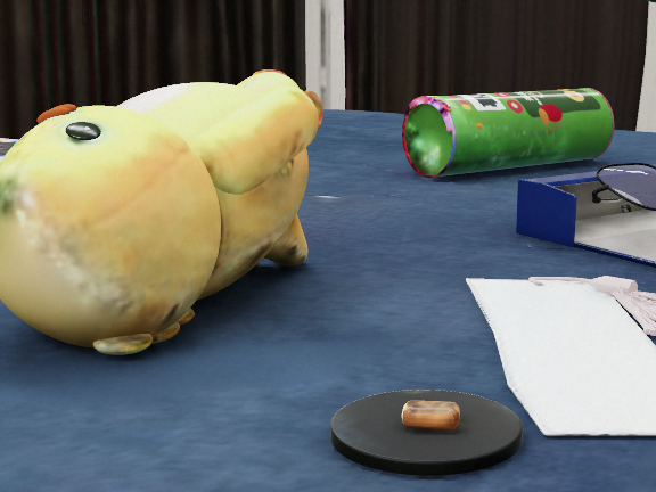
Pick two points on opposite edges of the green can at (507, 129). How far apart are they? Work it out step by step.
Actual size: about 6.6 cm
Edge pixels: (506, 92), (509, 168)
Size in pixels = sqrt((509 - 506)^2 + (168 - 92)^2) = 76 px
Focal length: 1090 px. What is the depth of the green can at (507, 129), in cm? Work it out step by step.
Distance = focal length * actual size / size in pixels = 1090 * 6.6 / 76 = 94.7 cm
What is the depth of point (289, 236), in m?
0.577
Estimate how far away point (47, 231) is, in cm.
41.9
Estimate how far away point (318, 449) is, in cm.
36.3
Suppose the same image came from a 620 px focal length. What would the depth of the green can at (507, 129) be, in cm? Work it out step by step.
Distance = focal length * actual size / size in pixels = 620 * 6.6 / 76 = 53.8 cm
